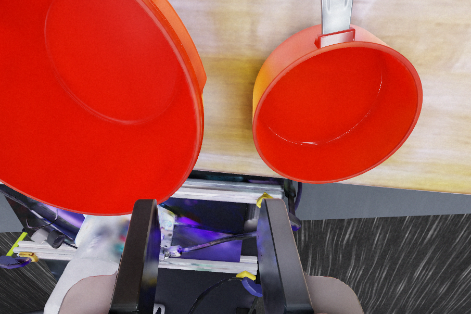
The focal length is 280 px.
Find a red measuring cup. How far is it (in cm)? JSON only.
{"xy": [327, 83], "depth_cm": 18.2}
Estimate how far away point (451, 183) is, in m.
0.229
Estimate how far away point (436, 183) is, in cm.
23.0
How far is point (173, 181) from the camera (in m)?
0.162
